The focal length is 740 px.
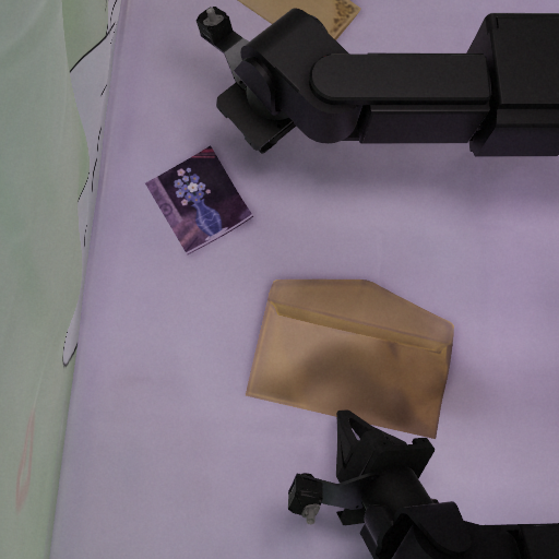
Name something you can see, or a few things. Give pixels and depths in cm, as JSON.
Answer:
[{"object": "brown paper envelope", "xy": [319, 360], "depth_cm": 82.1}]

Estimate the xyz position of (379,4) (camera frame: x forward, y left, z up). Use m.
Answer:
(0.950, -0.128, 0.351)

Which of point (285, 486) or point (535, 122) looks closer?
point (535, 122)

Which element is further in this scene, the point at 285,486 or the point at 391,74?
the point at 285,486

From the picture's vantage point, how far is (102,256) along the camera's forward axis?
835 mm

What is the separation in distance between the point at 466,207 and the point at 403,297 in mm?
139

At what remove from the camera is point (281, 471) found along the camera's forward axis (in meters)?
0.798

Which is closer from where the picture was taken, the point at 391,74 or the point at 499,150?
the point at 391,74

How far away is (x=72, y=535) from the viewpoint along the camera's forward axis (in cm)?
76.2

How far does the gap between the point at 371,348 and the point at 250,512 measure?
0.218 meters

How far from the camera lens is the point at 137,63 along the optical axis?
2.943ft

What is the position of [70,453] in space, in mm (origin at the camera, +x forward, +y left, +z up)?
(781, 219, -183)

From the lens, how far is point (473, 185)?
90.2 centimetres

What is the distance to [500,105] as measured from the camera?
609 mm

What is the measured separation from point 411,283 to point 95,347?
0.364m

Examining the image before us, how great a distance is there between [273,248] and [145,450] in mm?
265

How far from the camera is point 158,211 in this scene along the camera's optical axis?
2.804ft

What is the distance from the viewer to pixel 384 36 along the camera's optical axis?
37.00 inches
